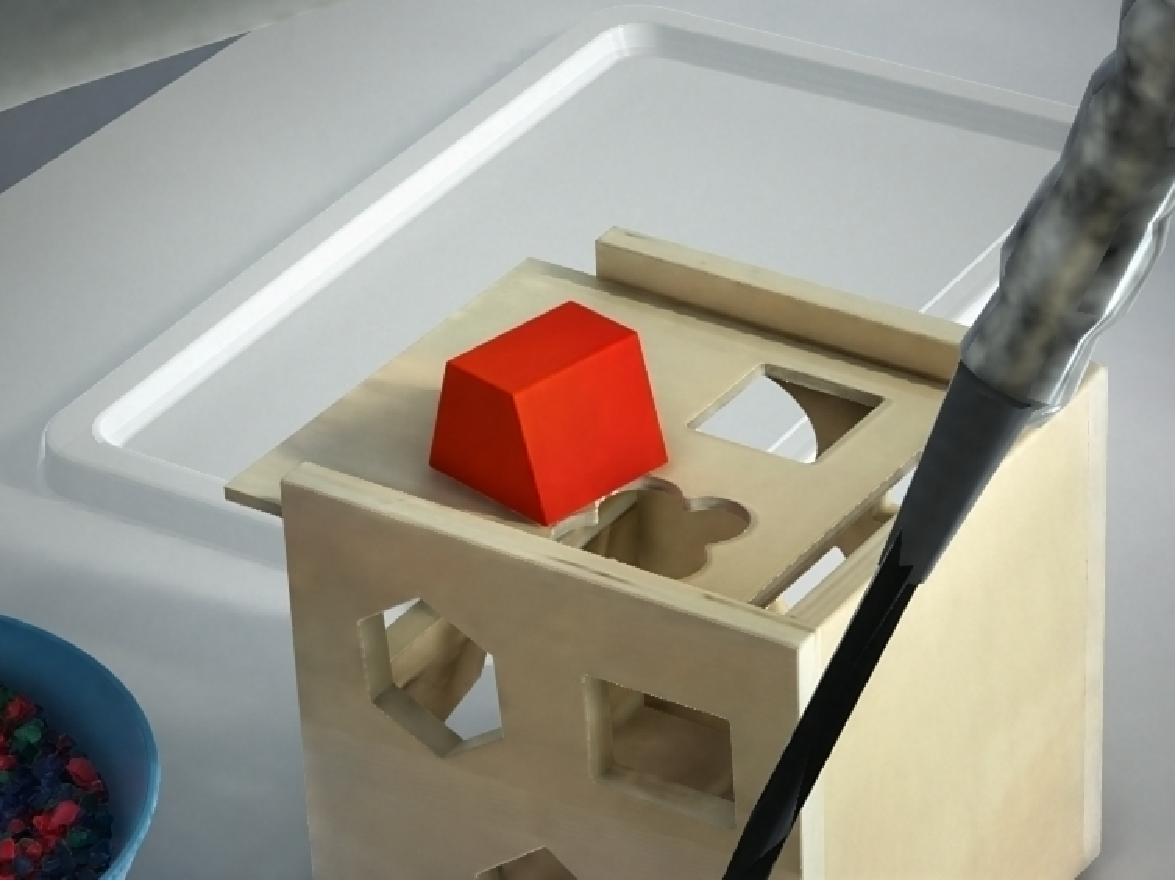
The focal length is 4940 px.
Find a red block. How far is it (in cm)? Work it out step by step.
Position in the image: (579, 434)
Edges: (440, 472), (645, 369)
Span in pixels = sqrt((645 - 440)**2 + (472 - 369)**2) = 229 px
True span ~ 5.4 cm
Depth = focal length * true span / span in pixels = 4940 * 5.4 / 229 = 116.5 cm
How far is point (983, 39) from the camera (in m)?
1.62
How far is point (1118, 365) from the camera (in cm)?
143.7
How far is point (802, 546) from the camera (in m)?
1.12
